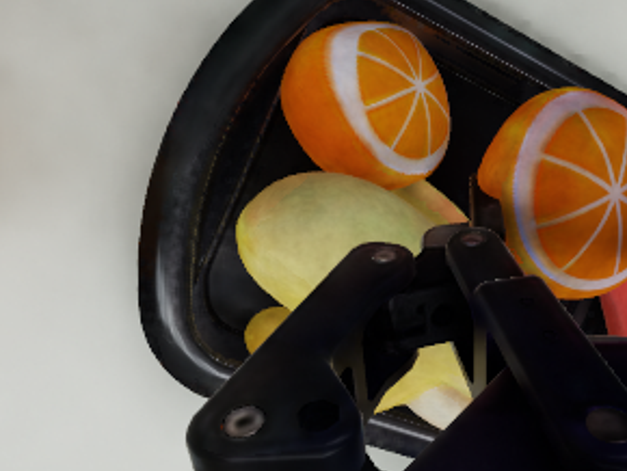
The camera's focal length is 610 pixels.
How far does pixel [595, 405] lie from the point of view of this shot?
roughly 73mm
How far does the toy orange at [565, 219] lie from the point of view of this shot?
roughly 137mm
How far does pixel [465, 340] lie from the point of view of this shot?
roughly 129mm
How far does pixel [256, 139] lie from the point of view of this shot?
roughly 200mm
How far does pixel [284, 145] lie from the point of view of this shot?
roughly 222mm
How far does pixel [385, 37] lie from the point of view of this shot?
roughly 188mm
